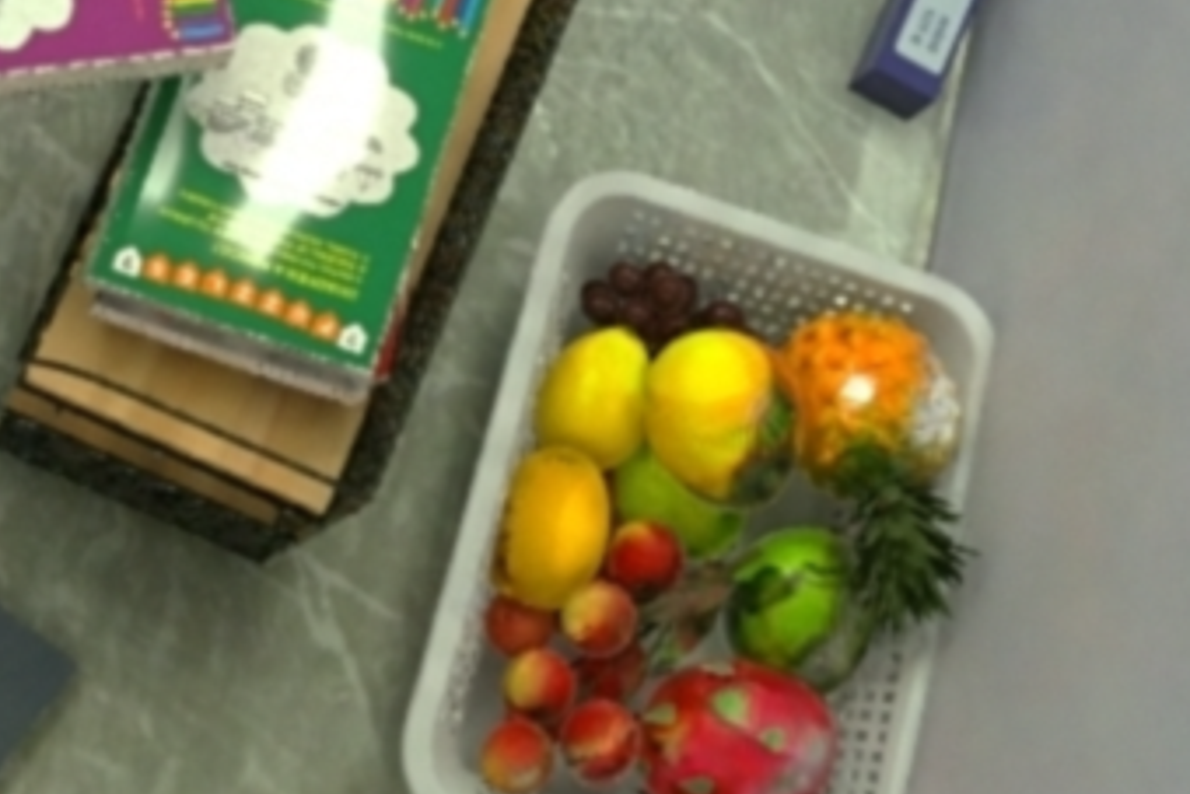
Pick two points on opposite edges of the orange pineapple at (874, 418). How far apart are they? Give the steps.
Real size ≈ 16.7 cm
Edge pixels: (858, 311), (906, 617)
Apparent size = √((906 - 858)² + (617 - 311)²) = 310 px
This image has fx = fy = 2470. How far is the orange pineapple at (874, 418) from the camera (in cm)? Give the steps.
Distance = focal length · real size / apparent size = 2470 · 16.7 / 310 = 133.1 cm
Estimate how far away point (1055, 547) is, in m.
1.182
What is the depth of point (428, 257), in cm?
120.1
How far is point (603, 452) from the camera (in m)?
1.286
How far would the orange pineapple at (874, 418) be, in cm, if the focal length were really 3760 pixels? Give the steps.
Distance = focal length · real size / apparent size = 3760 · 16.7 / 310 = 202.6 cm
